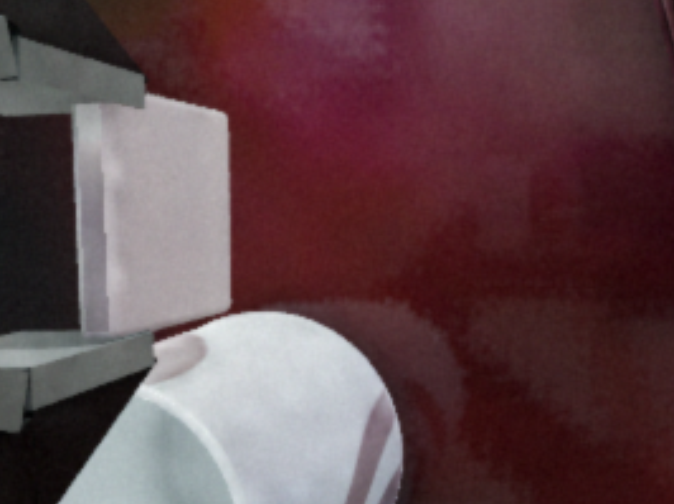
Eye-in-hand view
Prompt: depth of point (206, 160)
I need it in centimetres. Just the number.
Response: 18.8

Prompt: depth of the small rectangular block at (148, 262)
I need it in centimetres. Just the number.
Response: 16.6

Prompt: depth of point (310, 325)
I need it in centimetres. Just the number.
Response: 30.3

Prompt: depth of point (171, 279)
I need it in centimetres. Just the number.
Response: 17.4

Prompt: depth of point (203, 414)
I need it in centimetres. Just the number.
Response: 23.4

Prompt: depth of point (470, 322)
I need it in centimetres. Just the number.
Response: 29.3

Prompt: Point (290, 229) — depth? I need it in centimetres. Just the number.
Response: 31.9

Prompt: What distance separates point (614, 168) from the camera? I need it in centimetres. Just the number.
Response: 26.9

